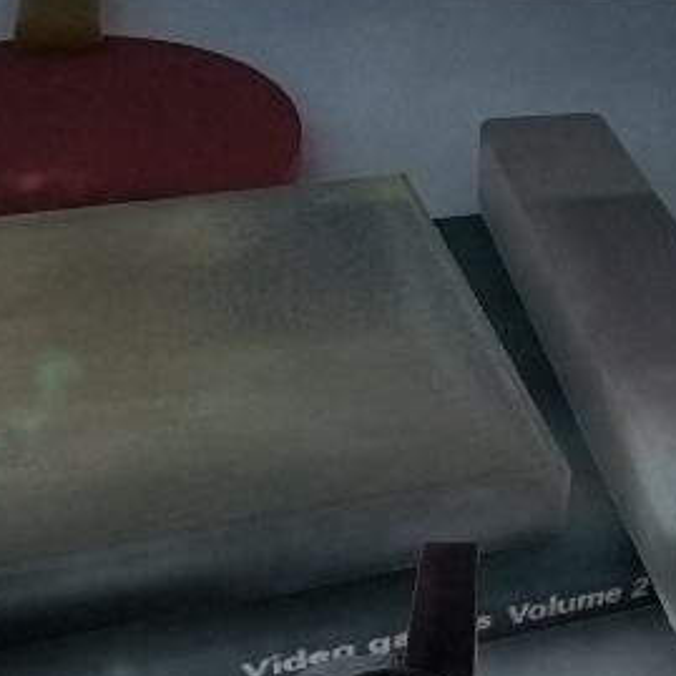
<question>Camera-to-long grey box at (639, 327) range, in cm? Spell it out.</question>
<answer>Twenty-four centimetres.</answer>
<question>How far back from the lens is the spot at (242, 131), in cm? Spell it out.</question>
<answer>Thirty-nine centimetres.</answer>
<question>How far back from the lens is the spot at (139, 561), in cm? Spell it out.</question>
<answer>Twenty-one centimetres.</answer>
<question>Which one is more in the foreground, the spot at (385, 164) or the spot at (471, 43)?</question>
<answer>The spot at (385, 164).</answer>
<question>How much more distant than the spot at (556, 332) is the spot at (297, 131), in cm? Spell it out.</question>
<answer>Twelve centimetres.</answer>
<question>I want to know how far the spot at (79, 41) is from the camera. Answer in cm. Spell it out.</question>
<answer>Forty-four centimetres.</answer>
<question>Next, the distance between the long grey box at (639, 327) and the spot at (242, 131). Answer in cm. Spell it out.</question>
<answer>Eighteen centimetres.</answer>
